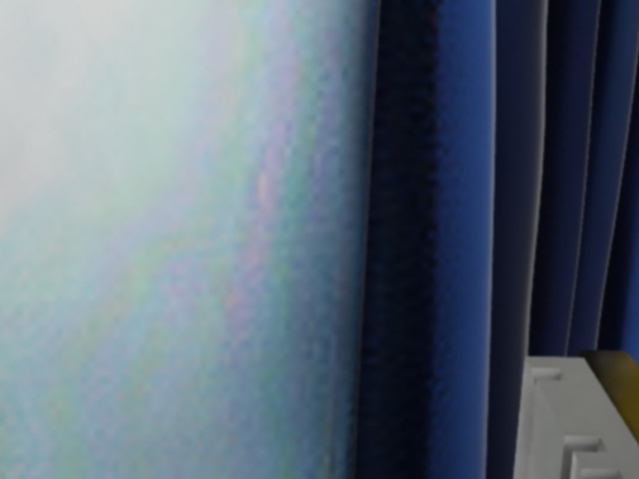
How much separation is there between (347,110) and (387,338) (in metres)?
0.03

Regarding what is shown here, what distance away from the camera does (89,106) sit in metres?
0.12

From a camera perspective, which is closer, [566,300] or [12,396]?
[12,396]

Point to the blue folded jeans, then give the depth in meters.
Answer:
(418, 420), 0.145 meters

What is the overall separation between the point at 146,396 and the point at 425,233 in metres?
0.04

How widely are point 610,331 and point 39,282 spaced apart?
15.9 centimetres

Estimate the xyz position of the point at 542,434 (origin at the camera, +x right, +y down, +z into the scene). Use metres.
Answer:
(0.014, 0.012, 0.072)

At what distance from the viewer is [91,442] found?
0.13 meters

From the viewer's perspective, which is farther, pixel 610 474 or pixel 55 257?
pixel 55 257

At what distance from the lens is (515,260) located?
183 millimetres

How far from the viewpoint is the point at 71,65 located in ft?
0.41

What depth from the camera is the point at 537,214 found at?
19.3 centimetres

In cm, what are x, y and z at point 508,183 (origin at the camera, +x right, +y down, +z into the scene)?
(2.9, -0.8, 17.7)

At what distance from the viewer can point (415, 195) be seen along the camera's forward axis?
14.0cm

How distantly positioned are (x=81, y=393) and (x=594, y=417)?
0.252 feet

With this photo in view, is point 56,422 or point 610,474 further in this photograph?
point 56,422

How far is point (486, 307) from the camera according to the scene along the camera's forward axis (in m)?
0.16

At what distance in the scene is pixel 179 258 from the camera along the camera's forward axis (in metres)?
0.13
